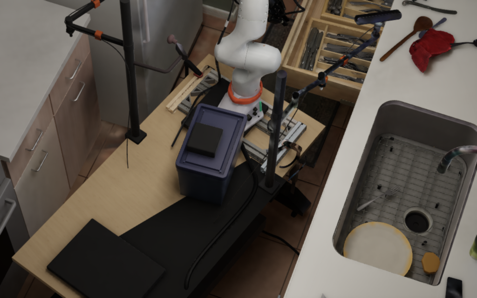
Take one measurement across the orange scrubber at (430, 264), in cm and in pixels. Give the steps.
Actual span ≈ 8.7 cm
Edges: (430, 252), (430, 274)
Apparent span = 274 - 252 = 22 px
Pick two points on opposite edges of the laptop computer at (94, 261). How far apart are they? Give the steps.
Actual span ≈ 36.1 cm
Edges: (68, 243), (144, 296)
Apparent span = sqrt((144 - 68)^2 + (296 - 243)^2) = 93 px
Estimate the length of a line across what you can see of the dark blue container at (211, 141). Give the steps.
Actual span ≈ 20.2 cm
Edges: (186, 133), (236, 150)
Apparent span = sqrt((236 - 186)^2 + (150 - 133)^2) = 53 px
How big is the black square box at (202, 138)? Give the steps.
Actual span ≈ 11.3 cm
Edges: (190, 136), (219, 143)
Apparent span = sqrt((219 - 190)^2 + (143 - 136)^2) = 30 px
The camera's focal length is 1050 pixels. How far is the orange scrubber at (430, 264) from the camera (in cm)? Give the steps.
Depth = focal length * actual span / apparent span = 1050 * 8.7 / 22 = 415.2 cm
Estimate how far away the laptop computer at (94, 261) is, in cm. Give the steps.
Depth = focal length * actual span / apparent span = 1050 * 36.1 / 93 = 407.6 cm
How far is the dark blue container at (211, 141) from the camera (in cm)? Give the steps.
Depth = focal length * actual span / apparent span = 1050 * 20.2 / 53 = 400.2 cm
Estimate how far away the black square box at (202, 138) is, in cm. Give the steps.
Depth = focal length * actual span / apparent span = 1050 * 11.3 / 30 = 395.5 cm
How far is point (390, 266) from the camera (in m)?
3.968
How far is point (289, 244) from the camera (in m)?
4.719
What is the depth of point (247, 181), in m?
4.130
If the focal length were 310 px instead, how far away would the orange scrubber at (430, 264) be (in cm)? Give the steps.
Depth = focal length * actual span / apparent span = 310 * 8.7 / 22 = 122.6 cm
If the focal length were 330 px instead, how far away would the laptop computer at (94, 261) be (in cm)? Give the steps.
Depth = focal length * actual span / apparent span = 330 * 36.1 / 93 = 128.1 cm
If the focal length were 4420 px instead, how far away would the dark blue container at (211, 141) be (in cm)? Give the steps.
Depth = focal length * actual span / apparent span = 4420 * 20.2 / 53 = 1684.6 cm
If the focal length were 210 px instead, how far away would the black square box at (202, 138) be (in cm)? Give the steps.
Depth = focal length * actual span / apparent span = 210 * 11.3 / 30 = 79.1 cm
